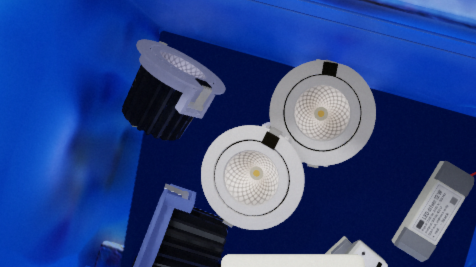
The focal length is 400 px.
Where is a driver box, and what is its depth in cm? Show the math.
Pixel: (430, 220)
Edges: (407, 252), (459, 168)
Apparent size = sqrt((459 - 407)^2 + (252 - 168)^2) = 99 px
True size: about 9.1 cm
Distance from the camera = focal length * true size / apparent size = 400 * 9.1 / 99 = 36.8 cm
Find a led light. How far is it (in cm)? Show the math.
Pixel: (307, 99)
Edges: (290, 71), (358, 151)
Apparent size = sqrt((358 - 290)^2 + (151 - 71)^2) = 105 px
True size: about 8.7 cm
Distance from the camera = focal length * true size / apparent size = 400 * 8.7 / 105 = 33.1 cm
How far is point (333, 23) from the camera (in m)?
0.235
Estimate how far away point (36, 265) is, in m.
0.310
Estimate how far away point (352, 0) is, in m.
0.195
